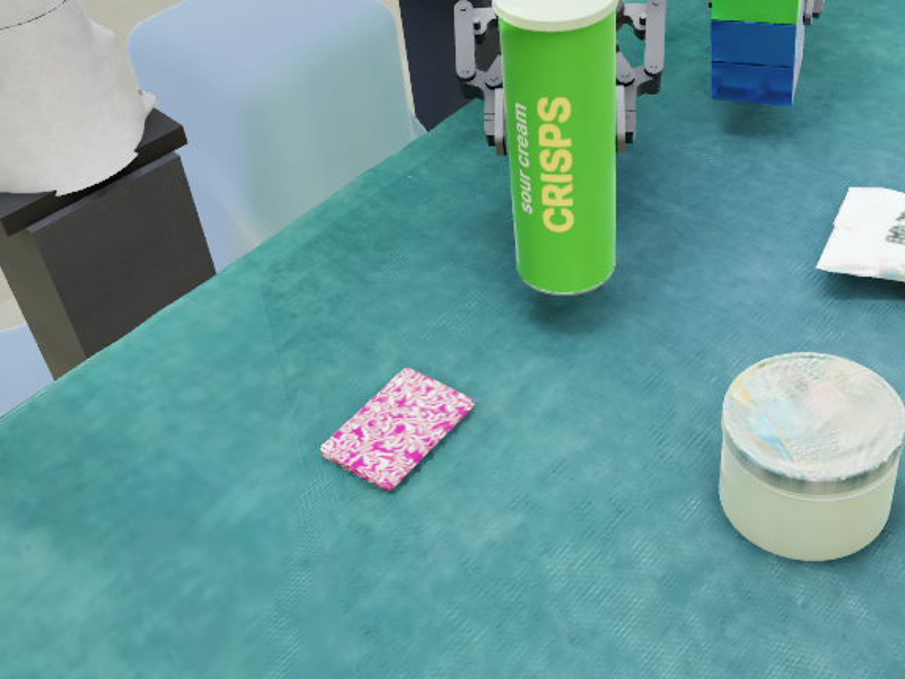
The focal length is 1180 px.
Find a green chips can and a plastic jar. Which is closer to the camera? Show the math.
Green chips can: pixel (549, 211), depth ≈ 73.6 cm
Plastic jar: pixel (783, 530), depth ≈ 65.8 cm
Compare the depths: 65.8 < 73.6
Closer to the camera: plastic jar
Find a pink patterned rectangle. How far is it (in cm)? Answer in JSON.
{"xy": [379, 448], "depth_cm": 74.3}
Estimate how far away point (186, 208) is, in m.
1.044
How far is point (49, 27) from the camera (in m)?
0.894
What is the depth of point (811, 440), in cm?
64.5
